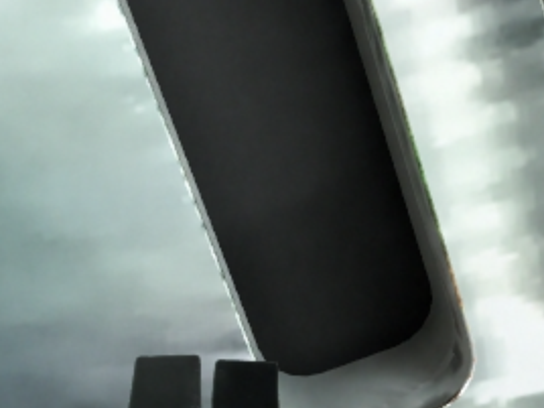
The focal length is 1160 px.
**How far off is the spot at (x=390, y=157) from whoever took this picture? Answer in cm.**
about 17.0 centimeters

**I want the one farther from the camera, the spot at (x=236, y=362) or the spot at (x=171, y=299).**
the spot at (x=171, y=299)

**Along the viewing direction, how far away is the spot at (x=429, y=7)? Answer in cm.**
about 14.1 centimeters

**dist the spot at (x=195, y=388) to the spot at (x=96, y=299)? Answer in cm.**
about 3.2 centimeters

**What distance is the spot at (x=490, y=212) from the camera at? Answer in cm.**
about 15.2 centimeters

